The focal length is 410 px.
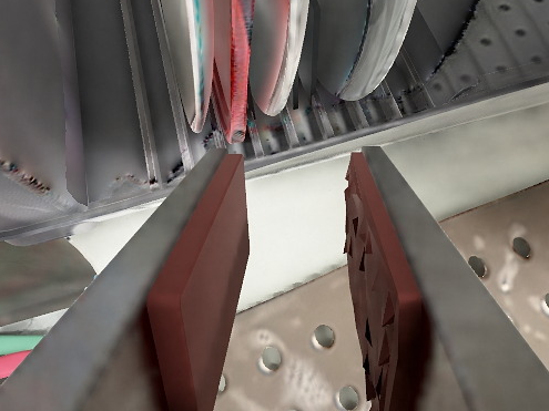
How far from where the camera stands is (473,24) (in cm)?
21.8

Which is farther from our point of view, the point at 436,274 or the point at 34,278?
the point at 34,278

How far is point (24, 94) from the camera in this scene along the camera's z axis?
17.4 centimetres

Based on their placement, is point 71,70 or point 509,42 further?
point 71,70

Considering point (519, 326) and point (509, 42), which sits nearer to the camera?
point (519, 326)

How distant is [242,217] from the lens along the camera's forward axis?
73 millimetres

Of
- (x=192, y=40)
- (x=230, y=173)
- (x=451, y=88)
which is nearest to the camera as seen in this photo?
(x=230, y=173)

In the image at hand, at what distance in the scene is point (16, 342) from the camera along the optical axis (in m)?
0.380

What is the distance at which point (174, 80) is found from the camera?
9.28 inches

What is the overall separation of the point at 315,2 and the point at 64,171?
13.9 cm

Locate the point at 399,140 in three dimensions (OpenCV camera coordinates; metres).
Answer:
(0.071, -0.037, 0.231)

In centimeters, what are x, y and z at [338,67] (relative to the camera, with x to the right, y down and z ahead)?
(3.3, -7.1, 20.8)

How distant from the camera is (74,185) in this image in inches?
8.05

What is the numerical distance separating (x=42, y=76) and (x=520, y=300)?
25.1 cm

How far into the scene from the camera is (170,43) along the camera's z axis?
251 millimetres

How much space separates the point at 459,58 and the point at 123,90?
189 mm

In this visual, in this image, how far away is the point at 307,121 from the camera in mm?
229

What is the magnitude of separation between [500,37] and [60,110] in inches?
9.15

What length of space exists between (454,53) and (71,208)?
20.9 centimetres

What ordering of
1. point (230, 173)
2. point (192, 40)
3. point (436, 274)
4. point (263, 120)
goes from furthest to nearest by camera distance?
point (263, 120)
point (192, 40)
point (230, 173)
point (436, 274)

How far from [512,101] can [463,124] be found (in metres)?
0.028

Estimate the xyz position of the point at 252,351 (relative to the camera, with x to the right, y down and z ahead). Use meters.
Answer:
(-0.010, 0.069, 0.191)

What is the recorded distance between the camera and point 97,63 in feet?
0.835
